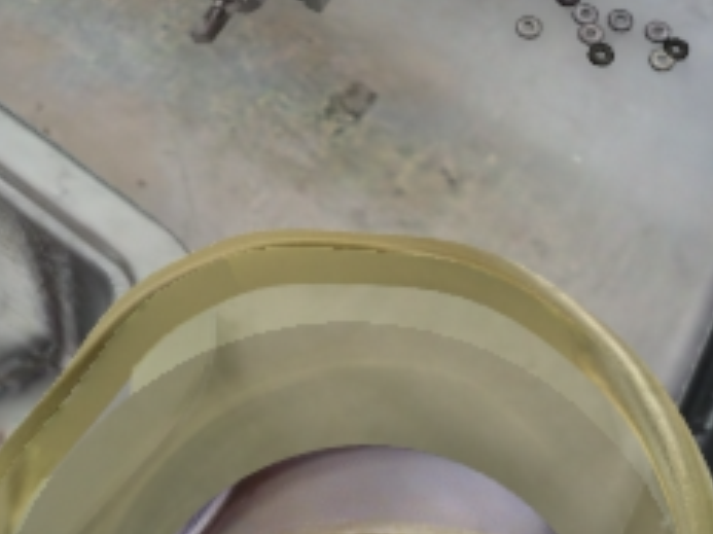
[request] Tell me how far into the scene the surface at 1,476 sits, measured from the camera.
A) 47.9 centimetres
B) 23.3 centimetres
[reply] B
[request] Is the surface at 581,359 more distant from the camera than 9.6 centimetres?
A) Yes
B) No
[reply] A
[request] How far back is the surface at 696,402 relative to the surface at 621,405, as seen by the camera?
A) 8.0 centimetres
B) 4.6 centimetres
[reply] A
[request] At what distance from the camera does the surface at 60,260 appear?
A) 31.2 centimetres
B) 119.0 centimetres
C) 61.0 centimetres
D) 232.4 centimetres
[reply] A
